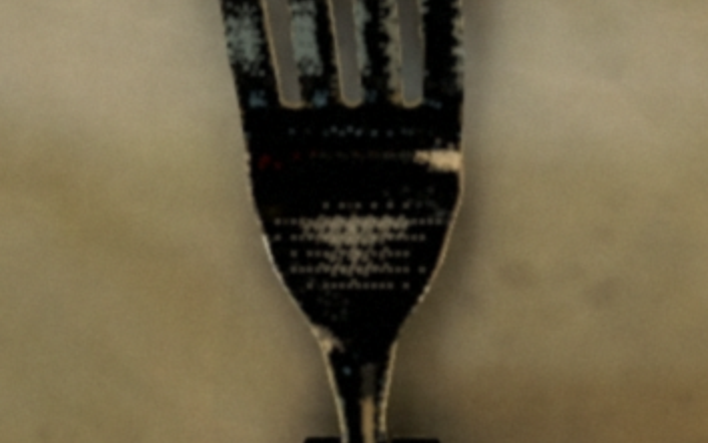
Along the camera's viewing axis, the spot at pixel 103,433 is 4.3in out.
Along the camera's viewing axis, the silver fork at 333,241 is 3.2in out.
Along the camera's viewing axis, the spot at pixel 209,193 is 3.4in out.
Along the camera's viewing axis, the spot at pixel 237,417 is 4.2in out.
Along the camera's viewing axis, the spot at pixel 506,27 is 2.8in out.
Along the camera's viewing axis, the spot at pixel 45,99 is 3.2in out.
